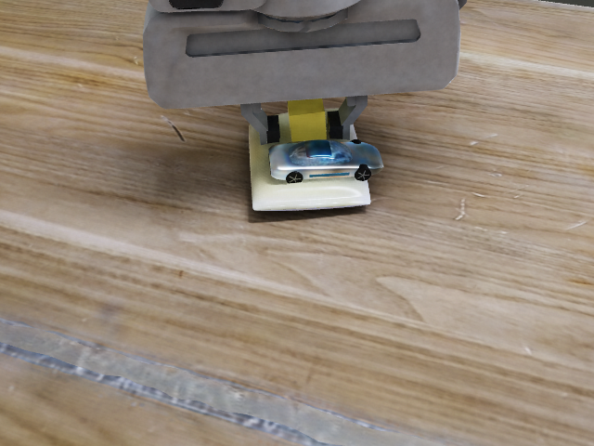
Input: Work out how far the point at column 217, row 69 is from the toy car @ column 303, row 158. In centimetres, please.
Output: Roughly 7.9 centimetres.
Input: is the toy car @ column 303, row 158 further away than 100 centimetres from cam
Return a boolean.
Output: false
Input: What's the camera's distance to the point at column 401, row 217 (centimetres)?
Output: About 42.8 centimetres from the camera.
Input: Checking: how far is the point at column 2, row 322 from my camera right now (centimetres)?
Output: 38.4 centimetres from the camera.
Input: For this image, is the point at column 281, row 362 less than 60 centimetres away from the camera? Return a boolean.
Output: true
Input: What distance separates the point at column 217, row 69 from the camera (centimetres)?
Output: Looks like 40.7 centimetres.
